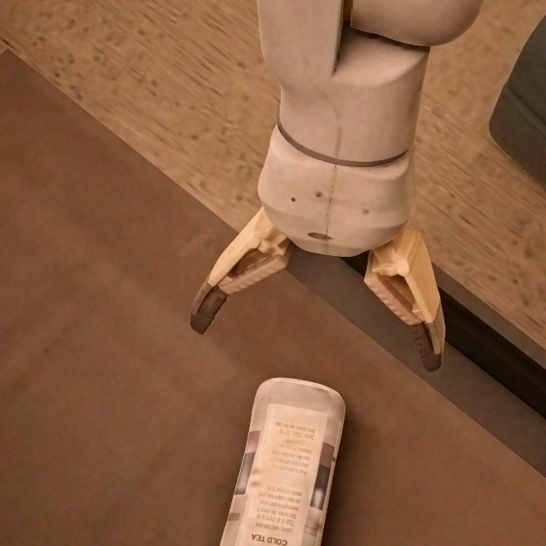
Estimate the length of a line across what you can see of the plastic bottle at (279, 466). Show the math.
Real span ≈ 5.9 cm
Endpoints: (243, 459), (332, 476)
Span in pixels = √((332 - 243)² + (476 - 459)²) = 91 px
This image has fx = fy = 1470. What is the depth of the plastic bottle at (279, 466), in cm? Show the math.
Depth = focal length · real span / span in pixels = 1470 · 5.9 / 91 = 95.3 cm
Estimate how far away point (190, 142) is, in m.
2.054
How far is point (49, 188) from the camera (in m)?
1.082
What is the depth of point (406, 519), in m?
1.006
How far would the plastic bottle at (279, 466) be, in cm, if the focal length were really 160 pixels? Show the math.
Depth = focal length · real span / span in pixels = 160 · 5.9 / 91 = 10.4 cm
